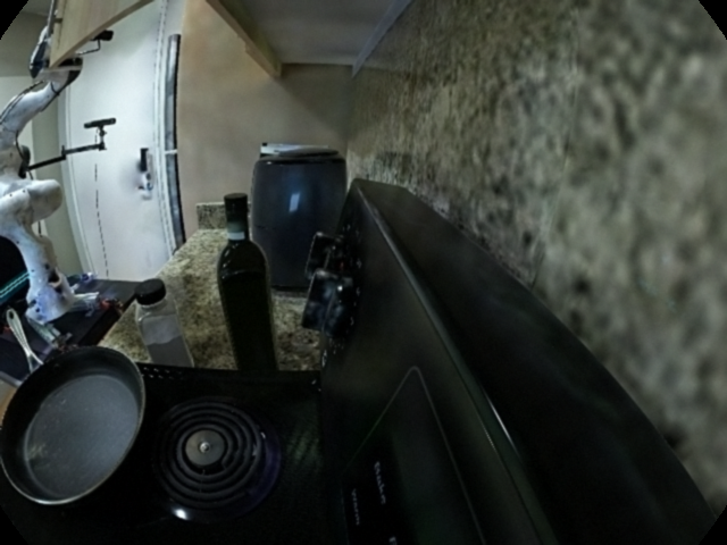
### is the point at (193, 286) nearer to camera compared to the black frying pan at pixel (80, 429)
Nope.

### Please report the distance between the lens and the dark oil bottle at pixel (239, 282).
Around 36.1 cm.

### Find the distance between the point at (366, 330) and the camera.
Around 15.0 cm.

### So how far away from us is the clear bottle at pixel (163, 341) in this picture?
Around 40.1 cm.

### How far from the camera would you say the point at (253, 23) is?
Around 42.5 cm.

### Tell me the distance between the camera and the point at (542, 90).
Around 11.1 cm.

